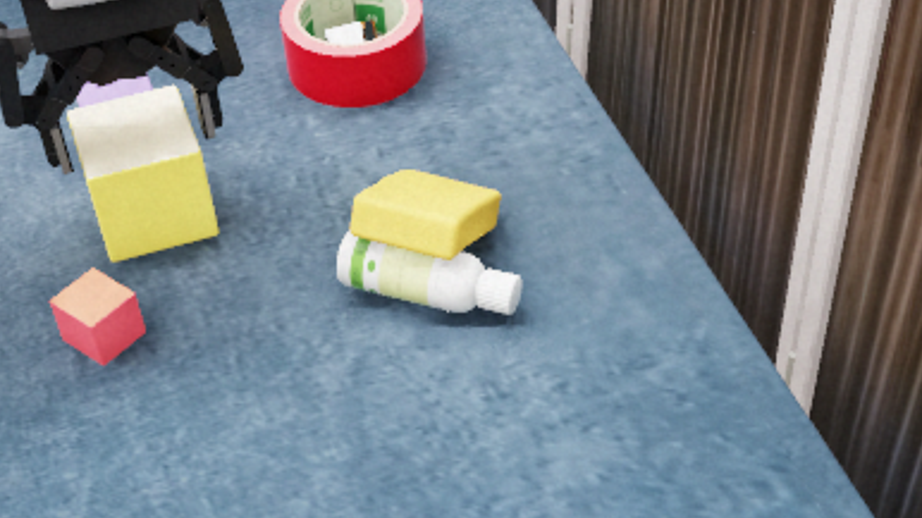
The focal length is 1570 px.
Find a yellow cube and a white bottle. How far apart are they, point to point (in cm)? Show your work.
Yellow cube: at (170, 185), depth ≈ 98.7 cm
White bottle: at (402, 268), depth ≈ 96.0 cm
Offset in the image plane ≈ 15.8 cm
Depth offset = 98.7 - 96.0 = 2.7 cm
Distance = √(offset in the image plane² + depth offset²) = √(15.8² + 2.7²) = 16.0 cm
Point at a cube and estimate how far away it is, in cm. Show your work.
Location: (82, 316)
Edges: (72, 284), (125, 348)
Size in the image = √((125 - 72)² + (348 - 284)²) = 83 px
Real size ≈ 5.0 cm
Depth = focal length · real size / size in the image = 1570 · 5.0 / 83 = 94.6 cm
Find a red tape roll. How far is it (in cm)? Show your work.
Location: (333, 5)
Edges: (284, 47), (424, 31)
Size in the image = √((424 - 284)² + (47 - 31)²) = 141 px
Real size ≈ 9.9 cm
Depth = focal length · real size / size in the image = 1570 · 9.9 / 141 = 110.2 cm
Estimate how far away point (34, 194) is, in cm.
106.4
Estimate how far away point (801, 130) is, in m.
1.434
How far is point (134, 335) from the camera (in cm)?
97.0
